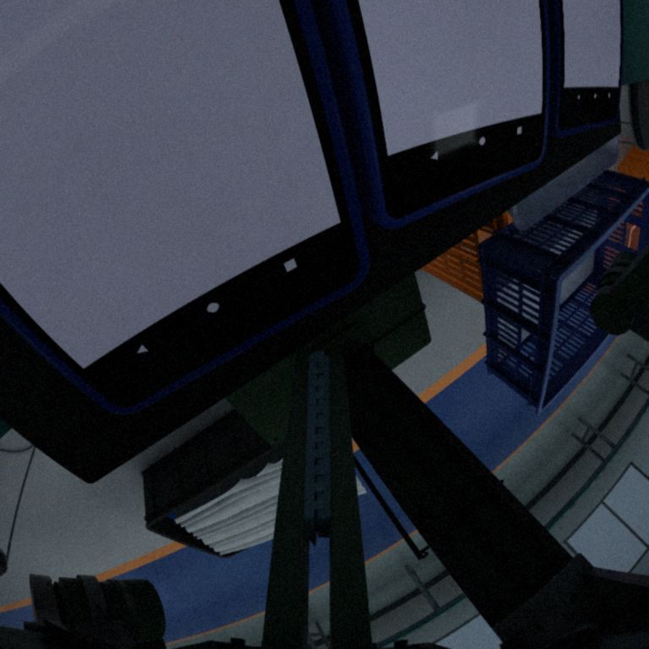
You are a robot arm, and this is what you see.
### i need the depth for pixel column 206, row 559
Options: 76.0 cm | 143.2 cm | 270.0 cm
143.2 cm

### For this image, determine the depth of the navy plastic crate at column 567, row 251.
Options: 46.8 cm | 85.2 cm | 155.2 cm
46.8 cm

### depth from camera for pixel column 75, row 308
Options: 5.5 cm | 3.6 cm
5.5 cm

